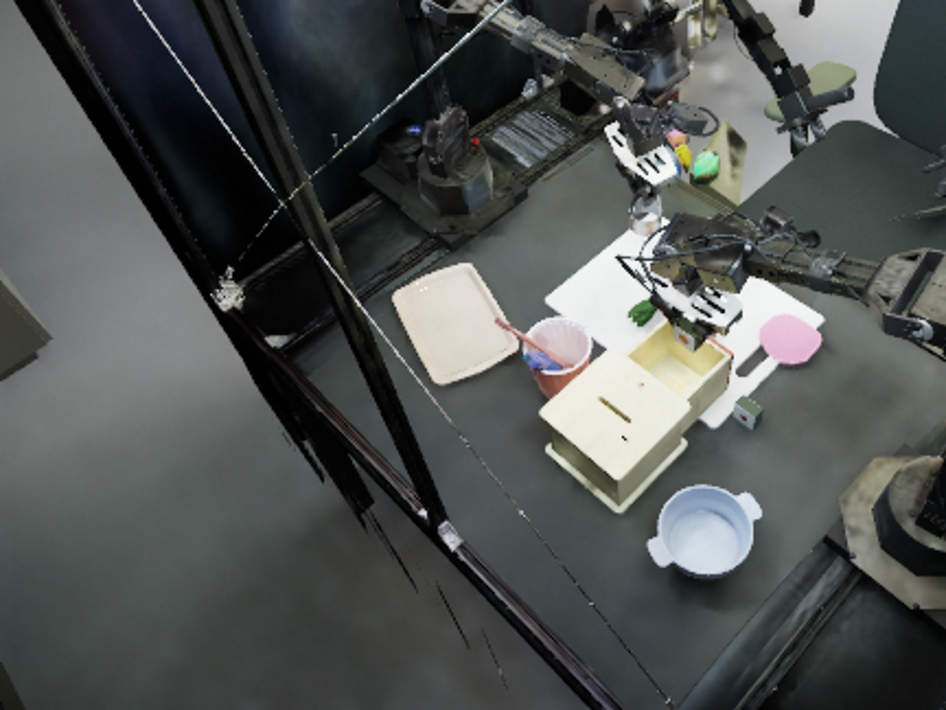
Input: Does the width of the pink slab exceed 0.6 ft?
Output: No
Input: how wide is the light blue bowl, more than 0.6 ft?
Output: No
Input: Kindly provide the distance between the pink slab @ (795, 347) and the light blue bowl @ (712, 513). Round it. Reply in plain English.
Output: The vector from the pink slab @ (795, 347) to the light blue bowl @ (712, 513) has a length of 1 ft.
